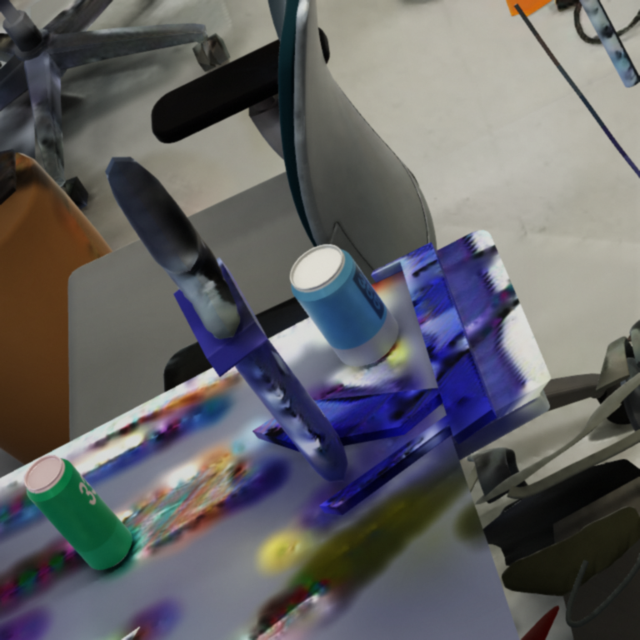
Q1. Which is farther from the spot the photo was taken from, the surface at column 375, row 361 or the surface at column 283, row 293? Reply in plain English.
A1. Measured from the camera, the farther of the surface at column 375, row 361 and the surface at column 283, row 293 is the surface at column 283, row 293.

Q2. Does the camera see the green can at column 79, row 513 at a greater distance than the surface at column 600, row 506?
A2. no

Q3. How much farther off is the surface at column 341, row 138 than the blue can at column 354, row 302? Use metres. A rough figure will do. Reply in plain English.
A3. The surface at column 341, row 138 is more remote from the camera than the blue can at column 354, row 302 by 0.5 meters.

Q4. Is the surface at column 241, row 68 set back farther from the camera than the surface at column 332, row 273?
A4. yes

Q5. The surface at column 632, row 600 — depth? Use metres. A rough figure will do. Reply in plain English.
A5. The camera is separated from the surface at column 632, row 600 by 3.2 meters.

